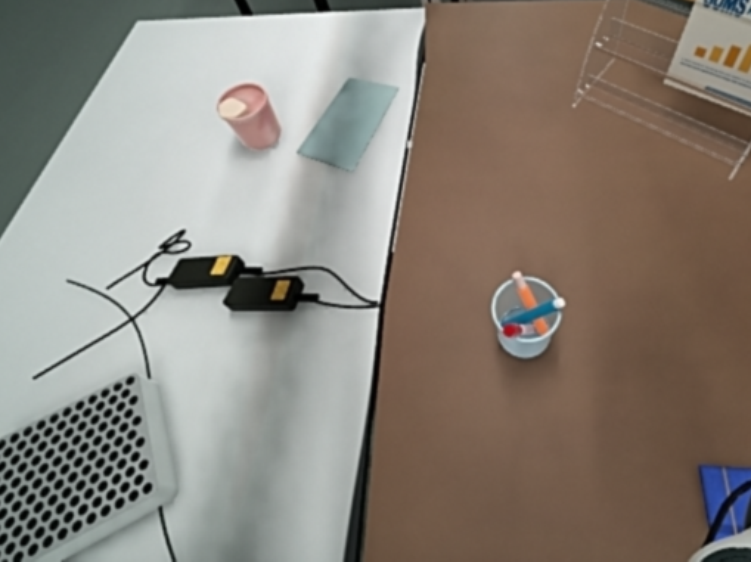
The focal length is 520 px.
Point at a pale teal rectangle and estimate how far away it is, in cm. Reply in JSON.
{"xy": [354, 115], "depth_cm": 105.6}
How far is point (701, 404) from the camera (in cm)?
70.6
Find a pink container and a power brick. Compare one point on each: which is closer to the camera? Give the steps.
Pink container: at (254, 123), depth ≈ 96.3 cm
Power brick: at (282, 300), depth ≈ 81.7 cm
Compare the depths: 81.7 < 96.3
Answer: power brick
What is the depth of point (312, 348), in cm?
80.2
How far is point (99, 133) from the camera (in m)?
1.102
